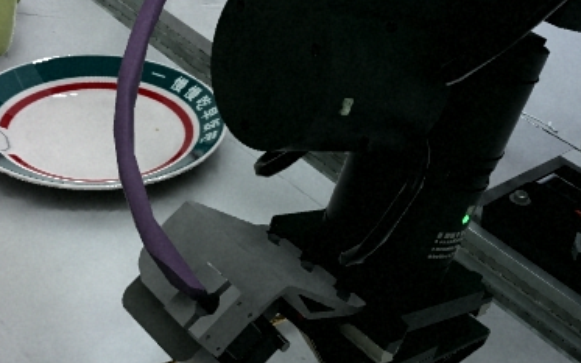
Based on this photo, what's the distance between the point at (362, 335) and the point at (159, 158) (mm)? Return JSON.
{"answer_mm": 355}

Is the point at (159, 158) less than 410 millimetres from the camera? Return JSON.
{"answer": false}

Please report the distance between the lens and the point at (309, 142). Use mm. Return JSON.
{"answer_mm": 249}

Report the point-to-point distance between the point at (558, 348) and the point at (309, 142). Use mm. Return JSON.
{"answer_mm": 349}

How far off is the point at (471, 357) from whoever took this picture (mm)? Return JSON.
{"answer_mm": 498}

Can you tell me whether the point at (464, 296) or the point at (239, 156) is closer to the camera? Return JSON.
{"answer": "point at (464, 296)"}

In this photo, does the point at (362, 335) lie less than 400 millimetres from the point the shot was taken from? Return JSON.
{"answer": true}

